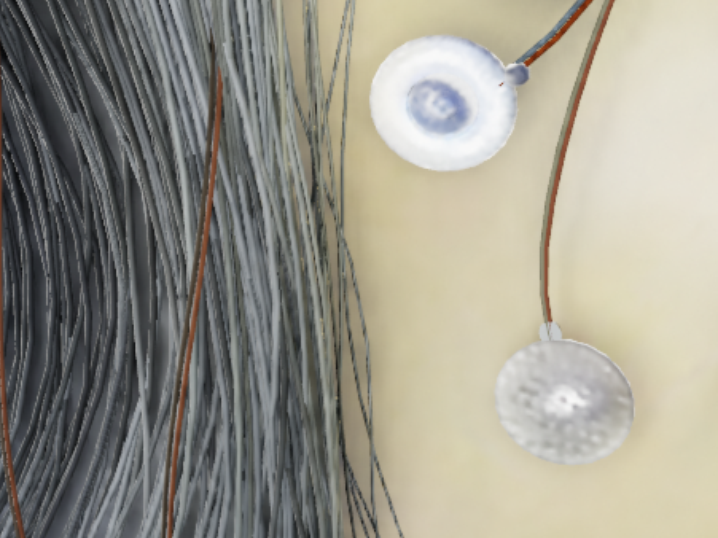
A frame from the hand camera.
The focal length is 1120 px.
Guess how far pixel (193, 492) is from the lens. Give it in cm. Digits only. 13.5
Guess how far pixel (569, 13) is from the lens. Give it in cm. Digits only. 11.4
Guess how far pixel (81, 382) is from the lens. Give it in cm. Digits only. 13.8
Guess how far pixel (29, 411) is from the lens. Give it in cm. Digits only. 14.3
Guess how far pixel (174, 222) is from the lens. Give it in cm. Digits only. 12.4
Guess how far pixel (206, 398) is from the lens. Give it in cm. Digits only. 13.2
